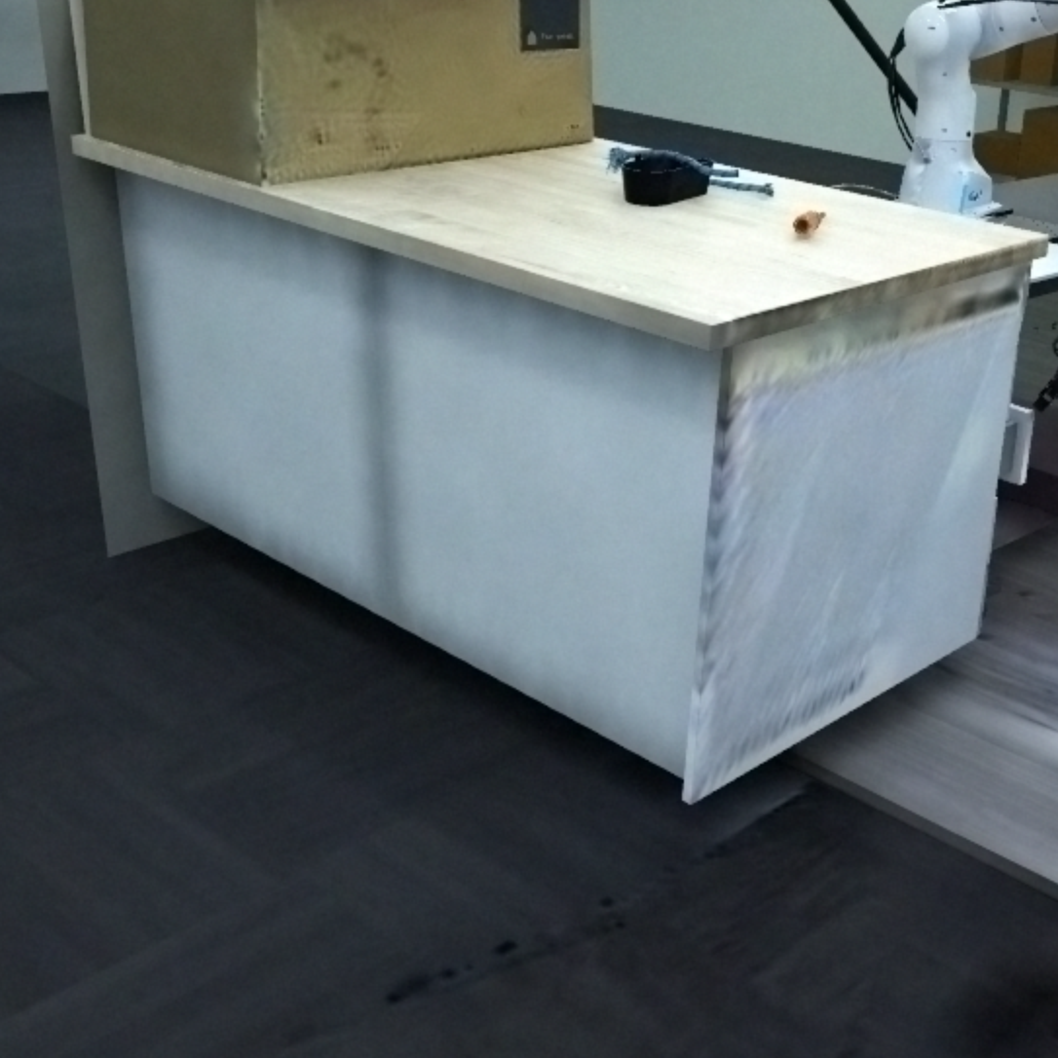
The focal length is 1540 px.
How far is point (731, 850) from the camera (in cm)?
235.1
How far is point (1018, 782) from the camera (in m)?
2.57
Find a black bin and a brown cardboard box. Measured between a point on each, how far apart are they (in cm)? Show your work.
Black bin: at (645, 174), depth ~ 250.1 cm
Brown cardboard box: at (437, 92), depth ~ 272.3 cm
Difference in the image plane ~ 43.2 cm
Depth difference = 272.3 - 250.1 = 22.2 cm
Straight-line distance = sqrt(difference in the image plane**2 + depth difference**2) = sqrt(43.2**2 + 22.2**2) = 48.6 cm
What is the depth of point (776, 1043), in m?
1.97
